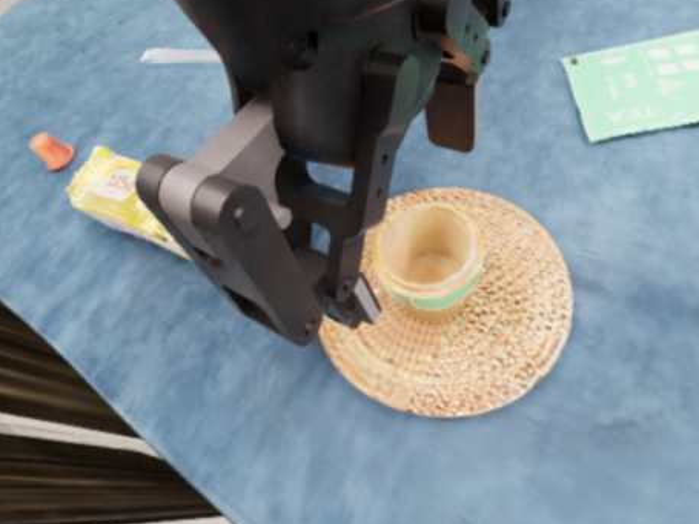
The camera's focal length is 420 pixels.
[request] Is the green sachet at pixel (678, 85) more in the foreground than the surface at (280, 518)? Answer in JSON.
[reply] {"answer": false}
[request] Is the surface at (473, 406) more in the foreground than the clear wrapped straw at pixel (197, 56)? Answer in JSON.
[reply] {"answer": true}
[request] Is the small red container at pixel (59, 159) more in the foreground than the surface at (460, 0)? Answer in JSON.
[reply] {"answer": false}
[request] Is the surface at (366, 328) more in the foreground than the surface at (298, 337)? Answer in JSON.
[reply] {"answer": false}
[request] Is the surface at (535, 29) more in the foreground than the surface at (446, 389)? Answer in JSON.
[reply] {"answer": false}
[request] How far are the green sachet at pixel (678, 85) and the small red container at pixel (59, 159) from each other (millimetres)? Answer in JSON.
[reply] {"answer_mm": 535}
